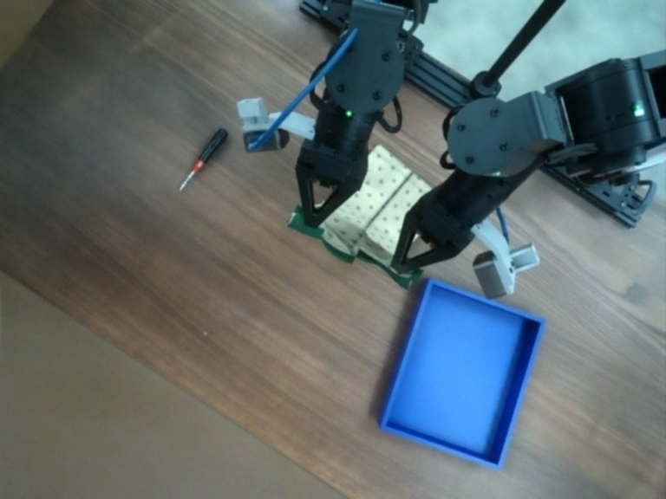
The depth of the box at (445,387) is 73.7 cm.
The depth of the spot at (581,47) is 161.0 cm.
The depth of the spot at (73,435) is 44.4 cm.
The depth of the spot at (665,388) is 76.4 cm.
The depth of the spot at (427,263) is 42.6 cm.
The depth of the spot at (370,355) is 73.9 cm.
